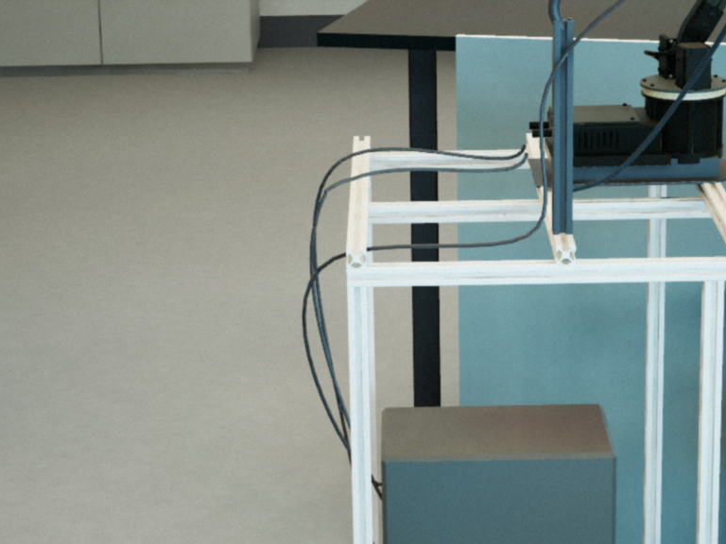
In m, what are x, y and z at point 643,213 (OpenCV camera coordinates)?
(0.311, -0.064, 2.452)

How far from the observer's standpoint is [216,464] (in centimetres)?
363.0

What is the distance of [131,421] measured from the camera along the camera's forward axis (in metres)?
3.831

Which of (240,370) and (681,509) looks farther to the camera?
(240,370)

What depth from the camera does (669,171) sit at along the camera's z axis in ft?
8.063

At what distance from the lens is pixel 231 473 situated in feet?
11.774

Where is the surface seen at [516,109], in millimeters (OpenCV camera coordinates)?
(210, -223, 3021)

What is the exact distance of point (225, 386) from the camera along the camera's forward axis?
13.103ft

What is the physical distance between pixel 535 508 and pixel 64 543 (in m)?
1.170

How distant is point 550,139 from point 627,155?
0.302ft

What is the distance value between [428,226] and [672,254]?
0.387 metres

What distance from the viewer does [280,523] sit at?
338.6cm

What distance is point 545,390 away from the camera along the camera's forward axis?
3.126m

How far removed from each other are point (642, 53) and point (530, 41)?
152 millimetres

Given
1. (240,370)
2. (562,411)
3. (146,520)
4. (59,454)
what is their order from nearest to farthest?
1. (562,411)
2. (146,520)
3. (59,454)
4. (240,370)

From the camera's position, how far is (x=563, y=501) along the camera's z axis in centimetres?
235.7

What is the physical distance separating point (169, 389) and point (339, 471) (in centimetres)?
51.8

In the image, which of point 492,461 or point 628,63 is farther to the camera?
point 628,63

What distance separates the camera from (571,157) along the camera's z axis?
2.229 m

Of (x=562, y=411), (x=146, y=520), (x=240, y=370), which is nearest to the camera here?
(x=562, y=411)

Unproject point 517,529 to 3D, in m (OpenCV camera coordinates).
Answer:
(0.165, 0.275, 2.367)

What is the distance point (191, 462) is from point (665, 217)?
1.390 m
